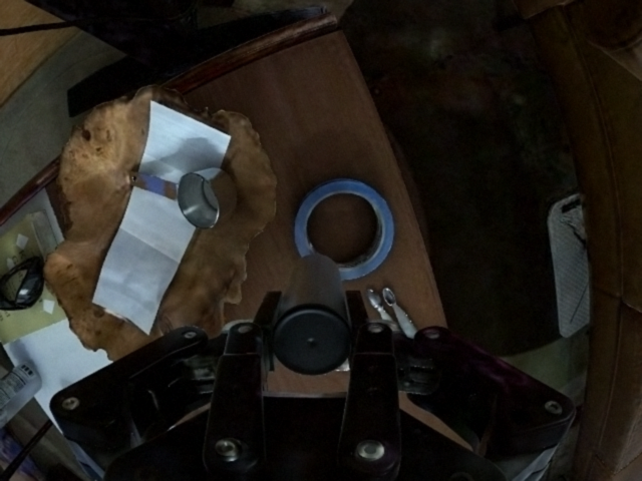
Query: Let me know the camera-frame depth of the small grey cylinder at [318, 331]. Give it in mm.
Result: 119 mm
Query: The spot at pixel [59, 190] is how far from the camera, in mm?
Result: 259 mm
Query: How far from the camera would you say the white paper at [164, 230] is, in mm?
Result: 308 mm
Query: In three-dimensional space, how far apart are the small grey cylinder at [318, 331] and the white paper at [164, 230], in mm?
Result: 252 mm
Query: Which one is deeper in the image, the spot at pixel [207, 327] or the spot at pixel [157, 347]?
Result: the spot at pixel [207, 327]
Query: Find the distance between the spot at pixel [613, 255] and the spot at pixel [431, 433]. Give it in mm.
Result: 769 mm
